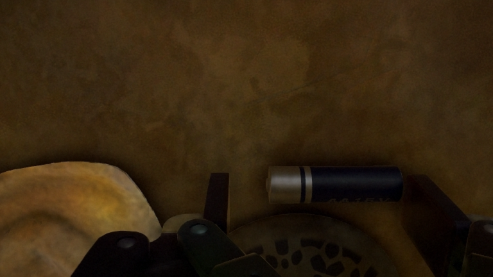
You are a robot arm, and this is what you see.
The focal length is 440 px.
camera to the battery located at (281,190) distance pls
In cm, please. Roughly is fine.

16 centimeters

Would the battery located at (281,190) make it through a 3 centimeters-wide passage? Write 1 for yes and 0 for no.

1

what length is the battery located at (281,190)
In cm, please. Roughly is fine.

5 centimeters

